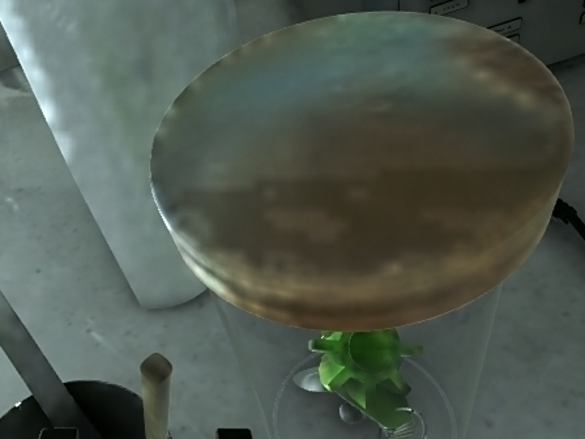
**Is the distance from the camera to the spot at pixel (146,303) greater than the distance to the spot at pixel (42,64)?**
yes

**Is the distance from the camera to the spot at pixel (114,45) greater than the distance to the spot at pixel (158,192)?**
yes

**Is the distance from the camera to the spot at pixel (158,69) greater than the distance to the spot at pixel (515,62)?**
yes

